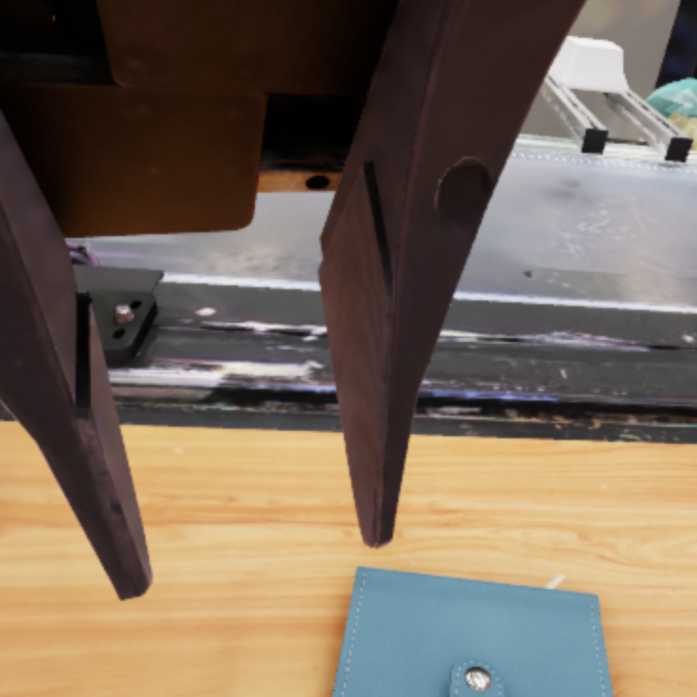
Any idea how far point (233, 652) is from the card holder near (408, 631)? In the real scene, point (233, 652) and the card holder near (408, 631) are separated by 0.070 m, point to point.
please estimate depth for point (233, 652) Point (233, 652) sits 0.243 m from the camera.
What distance separates point (316, 552) from the camera? Measured from the camera, point (316, 552) is 0.284 m away.
What depth would a depth sensor at the camera report for the card holder near (408, 631)? The distance between the lens and the card holder near (408, 631) is 0.232 m.
Point (8, 612) farther than point (354, 688) by? Point (8, 612) is more remote from the camera than point (354, 688) by 0.048 m.
In this picture, how far from the camera is point (14, 446)? Looking through the camera, point (14, 446) is about 0.344 m away.
In this picture, how far from the camera is point (484, 272)? From where the picture was taken, point (484, 272) is about 0.522 m away.
Looking at this photo, what's the depth of point (212, 44)? From the lens, point (212, 44) is about 0.104 m away.
